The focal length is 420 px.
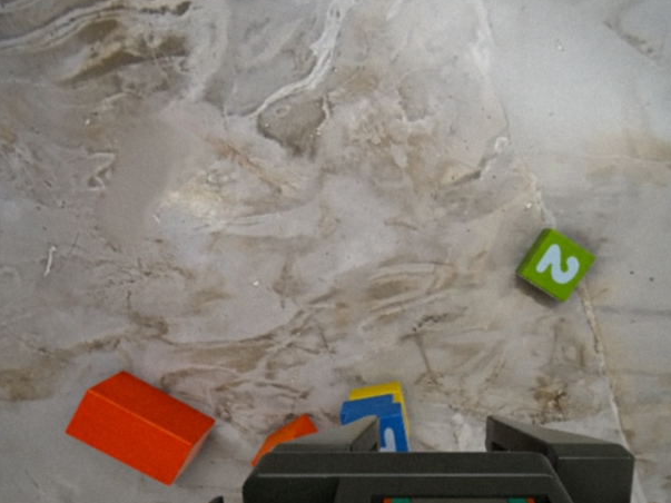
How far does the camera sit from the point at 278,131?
0.775 ft

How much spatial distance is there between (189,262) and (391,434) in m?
0.142

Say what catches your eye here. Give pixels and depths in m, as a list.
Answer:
- red block [147, 417]: 0.228 m
- green square block [549, 270]: 0.204 m

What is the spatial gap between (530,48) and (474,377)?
0.177 metres

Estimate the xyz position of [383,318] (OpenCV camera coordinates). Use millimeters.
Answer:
(29, 39, 234)

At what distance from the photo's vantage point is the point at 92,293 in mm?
258

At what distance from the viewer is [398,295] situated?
9.11 inches

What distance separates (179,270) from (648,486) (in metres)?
0.302

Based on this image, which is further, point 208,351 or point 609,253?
point 208,351

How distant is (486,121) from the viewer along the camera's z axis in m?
0.219

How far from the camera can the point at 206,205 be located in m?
0.245

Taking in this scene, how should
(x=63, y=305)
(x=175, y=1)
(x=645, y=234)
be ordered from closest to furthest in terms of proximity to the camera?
(x=645, y=234)
(x=175, y=1)
(x=63, y=305)

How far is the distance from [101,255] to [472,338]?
0.680ft

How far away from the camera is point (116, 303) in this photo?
0.256m

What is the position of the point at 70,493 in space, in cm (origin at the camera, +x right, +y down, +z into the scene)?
(-15.3, 14.6, 26.9)

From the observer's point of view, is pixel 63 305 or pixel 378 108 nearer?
pixel 378 108

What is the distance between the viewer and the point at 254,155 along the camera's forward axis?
0.239 m

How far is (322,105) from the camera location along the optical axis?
232mm
